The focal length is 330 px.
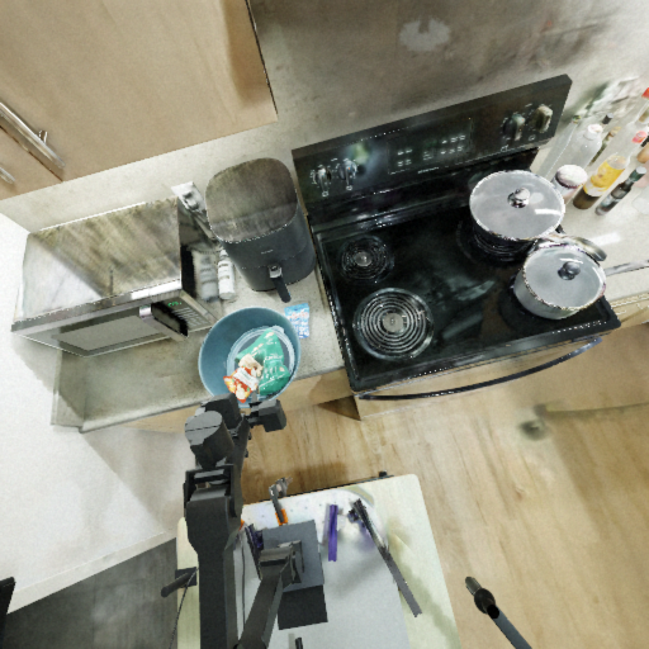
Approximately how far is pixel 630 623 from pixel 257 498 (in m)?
1.68

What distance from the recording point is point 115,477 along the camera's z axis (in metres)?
1.16

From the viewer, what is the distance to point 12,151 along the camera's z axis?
1.745 feet

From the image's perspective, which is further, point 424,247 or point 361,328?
point 424,247

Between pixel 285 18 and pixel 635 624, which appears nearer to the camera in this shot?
pixel 285 18

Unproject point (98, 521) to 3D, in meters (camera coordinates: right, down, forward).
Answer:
(-0.714, 0.622, 1.039)

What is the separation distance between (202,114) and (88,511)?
1158mm

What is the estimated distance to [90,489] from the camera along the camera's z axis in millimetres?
1039

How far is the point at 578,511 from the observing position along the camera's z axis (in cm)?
152.0

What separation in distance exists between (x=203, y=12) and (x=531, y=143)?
0.95 m

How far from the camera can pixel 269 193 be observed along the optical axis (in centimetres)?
91.1

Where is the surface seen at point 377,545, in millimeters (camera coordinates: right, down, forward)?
(131, 553, 823)

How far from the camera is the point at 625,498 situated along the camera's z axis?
1516 millimetres

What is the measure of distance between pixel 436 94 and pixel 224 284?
2.779 ft

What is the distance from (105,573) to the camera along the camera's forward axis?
1.66m

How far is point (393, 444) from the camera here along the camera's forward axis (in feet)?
5.64

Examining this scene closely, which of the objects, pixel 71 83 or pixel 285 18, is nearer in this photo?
pixel 71 83
